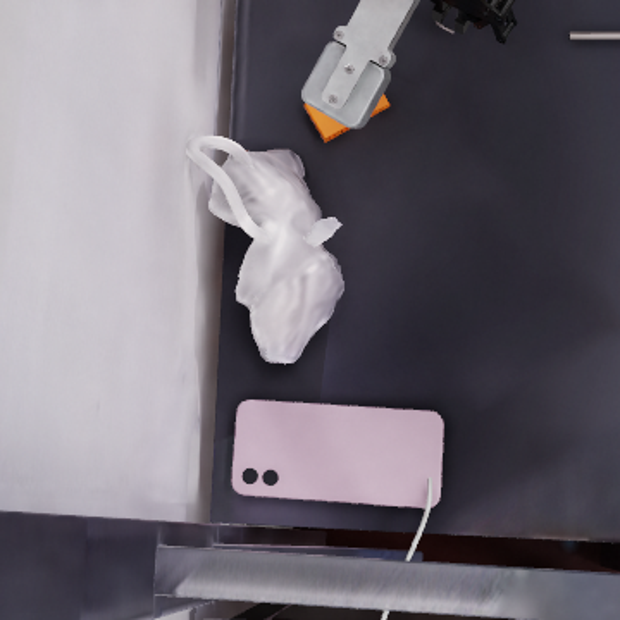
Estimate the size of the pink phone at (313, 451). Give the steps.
True size ≈ 15.1 cm
Edge pixels: (234, 447), (442, 460)
Size in pixels = √((442 − 234)² + (460 − 447)²) = 208 px
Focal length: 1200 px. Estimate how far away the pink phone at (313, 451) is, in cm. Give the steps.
Distance from the camera = focal length × true size ÷ size in pixels = 1200 × 15.1 ÷ 208 = 87.1 cm
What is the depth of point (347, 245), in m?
0.905
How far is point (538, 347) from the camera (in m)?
0.876
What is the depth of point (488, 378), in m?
0.876
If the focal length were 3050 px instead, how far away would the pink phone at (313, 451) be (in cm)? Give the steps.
Distance from the camera = focal length × true size ÷ size in pixels = 3050 × 15.1 ÷ 208 = 221.4 cm
